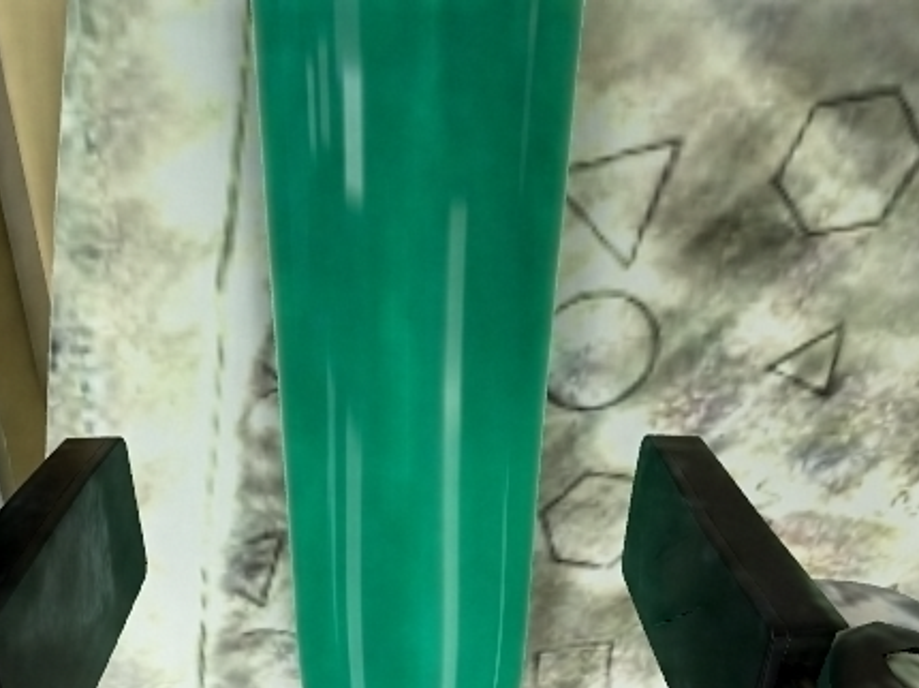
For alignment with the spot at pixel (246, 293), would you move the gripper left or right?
left

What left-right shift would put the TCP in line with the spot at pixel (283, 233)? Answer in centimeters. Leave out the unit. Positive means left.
+1.5

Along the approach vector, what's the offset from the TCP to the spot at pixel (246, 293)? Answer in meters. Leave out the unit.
0.047

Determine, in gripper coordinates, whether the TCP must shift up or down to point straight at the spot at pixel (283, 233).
up

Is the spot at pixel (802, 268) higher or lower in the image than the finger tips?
higher

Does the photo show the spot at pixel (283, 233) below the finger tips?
no

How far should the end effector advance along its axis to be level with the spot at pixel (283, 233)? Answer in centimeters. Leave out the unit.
2.4

